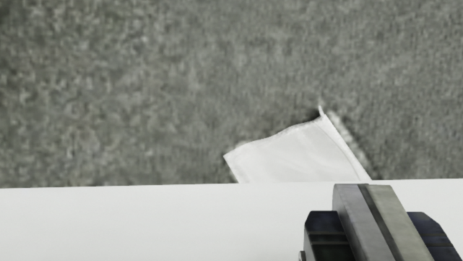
What left/right and up/down correction puts pixel (147, 256) dead ahead of the jaws (cm)? No need to be exact.
=> left by 4 / down by 5
tcp to pixel (147, 256) along the approach axis, how far
In cm, please. No need to be exact.
=> 8
quick check: pixel (245, 198) left or right of the tool tip
=> left
Teleop check — nudging the hand 20 cm forward, would it still be short of pixel (245, 198)? (yes/no)
=> no
